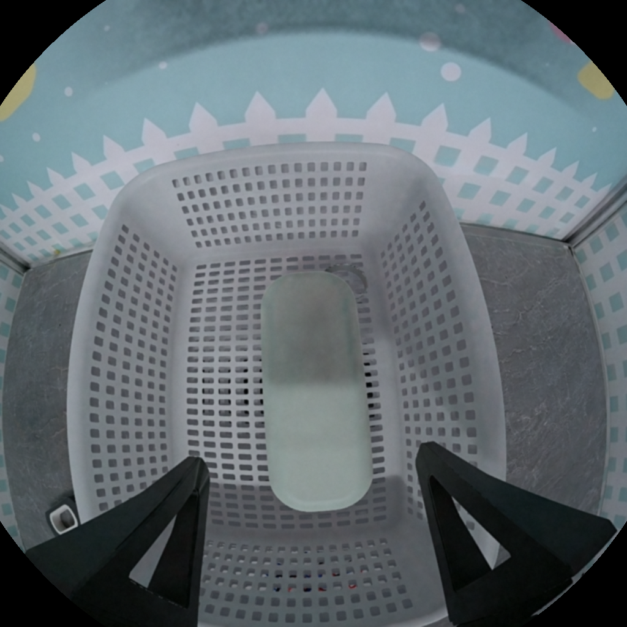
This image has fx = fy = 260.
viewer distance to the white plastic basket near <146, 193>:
17.6 cm
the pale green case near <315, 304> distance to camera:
18.8 cm
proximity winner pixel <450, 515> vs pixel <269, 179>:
pixel <450, 515>
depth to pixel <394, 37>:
11.8 cm
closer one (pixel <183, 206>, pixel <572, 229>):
pixel <183, 206>
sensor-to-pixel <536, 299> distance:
27.6 cm
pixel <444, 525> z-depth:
6.3 cm
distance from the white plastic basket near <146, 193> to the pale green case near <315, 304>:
17.7 cm
